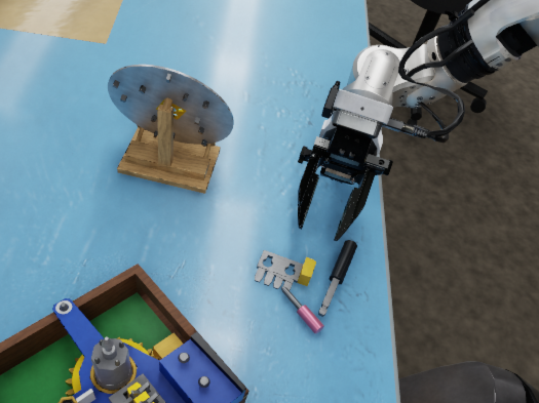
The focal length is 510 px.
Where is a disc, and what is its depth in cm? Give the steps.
Pixel: (149, 87)
Edges: (107, 89), (233, 121)
Apparent size = sqrt((233 - 107)^2 + (121 - 89)^2) = 130 px
True size: about 13.1 cm
Depth = focal length * true size / apparent size = 510 * 13.1 / 130 = 51.4 cm
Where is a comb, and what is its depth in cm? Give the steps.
Pixel: (300, 272)
Edges: (256, 267), (311, 276)
Apparent size = sqrt((311 - 256)^2 + (276 - 267)^2) = 56 px
True size: about 5.7 cm
Depth = focal length * true size / apparent size = 510 * 5.7 / 56 = 51.9 cm
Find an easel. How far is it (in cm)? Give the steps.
Pixel: (162, 156)
Edges: (135, 132), (216, 160)
Apparent size = sqrt((216 - 135)^2 + (160 - 132)^2) = 86 px
True size: about 9.6 cm
Depth = focal length * true size / apparent size = 510 * 9.6 / 86 = 56.9 cm
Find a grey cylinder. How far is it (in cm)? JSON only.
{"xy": [112, 373], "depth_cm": 35.7}
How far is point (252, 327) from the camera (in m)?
0.48
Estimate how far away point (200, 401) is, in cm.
36.4
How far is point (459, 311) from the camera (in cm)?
148.9
